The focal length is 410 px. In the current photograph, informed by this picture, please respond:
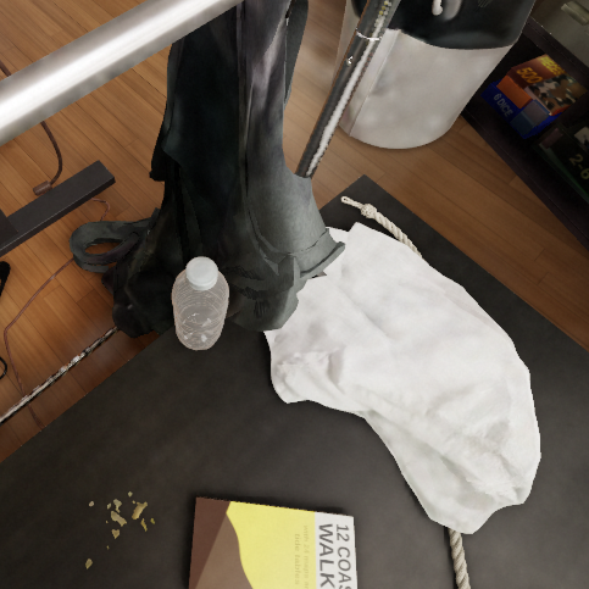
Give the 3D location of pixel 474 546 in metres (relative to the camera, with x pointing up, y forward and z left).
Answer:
(-0.271, 0.551, -0.169)

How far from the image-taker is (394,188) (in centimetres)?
128.9

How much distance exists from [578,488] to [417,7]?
0.952m

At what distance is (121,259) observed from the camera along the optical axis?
0.939 metres

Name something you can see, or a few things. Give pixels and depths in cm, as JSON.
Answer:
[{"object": "book", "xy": [317, 579], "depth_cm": 46.9}, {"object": "clear water bottle", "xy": [209, 315], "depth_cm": 39.4}, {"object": "white cloth", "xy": [448, 389], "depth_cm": 52.7}]

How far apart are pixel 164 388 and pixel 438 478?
325 mm

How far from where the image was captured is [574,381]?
660 mm

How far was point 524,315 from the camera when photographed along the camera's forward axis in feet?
2.221

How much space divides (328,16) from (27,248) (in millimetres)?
1321

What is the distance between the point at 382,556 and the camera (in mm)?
517

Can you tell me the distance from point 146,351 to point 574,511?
1.733 ft

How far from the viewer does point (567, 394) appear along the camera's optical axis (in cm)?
65.1

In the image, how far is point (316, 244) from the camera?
355 mm

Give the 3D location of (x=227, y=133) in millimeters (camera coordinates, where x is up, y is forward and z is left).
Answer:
(182, 434, 88)

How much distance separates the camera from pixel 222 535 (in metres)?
0.453
